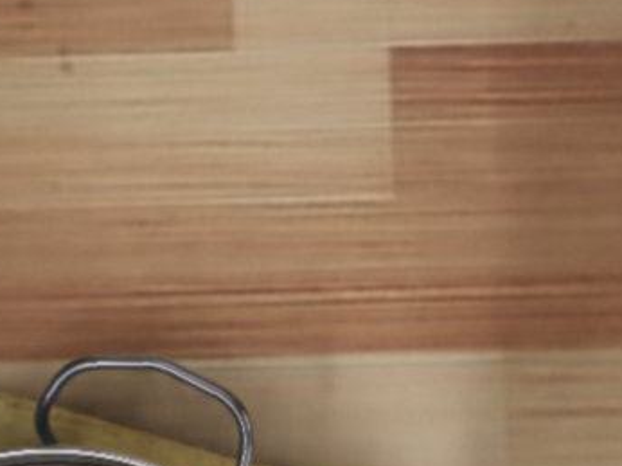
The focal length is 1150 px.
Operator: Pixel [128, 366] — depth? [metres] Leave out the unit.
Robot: 0.194
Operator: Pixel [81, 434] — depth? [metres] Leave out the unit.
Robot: 0.223
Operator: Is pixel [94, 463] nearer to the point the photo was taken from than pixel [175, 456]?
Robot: Yes
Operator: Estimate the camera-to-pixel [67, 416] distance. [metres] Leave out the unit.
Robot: 0.226
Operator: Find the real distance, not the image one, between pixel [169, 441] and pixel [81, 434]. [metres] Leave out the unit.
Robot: 0.017
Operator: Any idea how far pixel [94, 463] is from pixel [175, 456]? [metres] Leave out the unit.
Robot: 0.031
